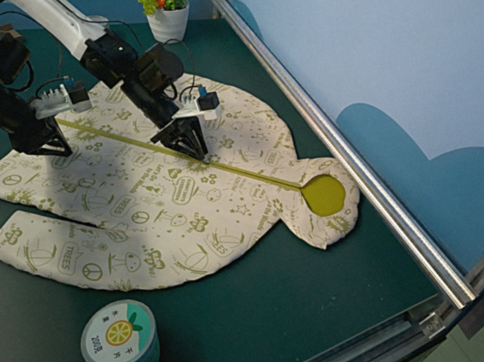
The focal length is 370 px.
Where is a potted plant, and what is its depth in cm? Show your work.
Position in the image: (170, 5)
Endpoints: (147, 17), (186, 0)
Apparent size = √((186 − 147)² + (17 − 0)²) = 43 px
Physical size ≈ 13.6 cm
Distance from the camera = focal length × physical size / apparent size = 370 × 13.6 / 43 = 117.0 cm
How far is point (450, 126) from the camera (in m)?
0.583
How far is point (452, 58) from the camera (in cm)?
55.3
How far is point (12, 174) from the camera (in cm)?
68.6
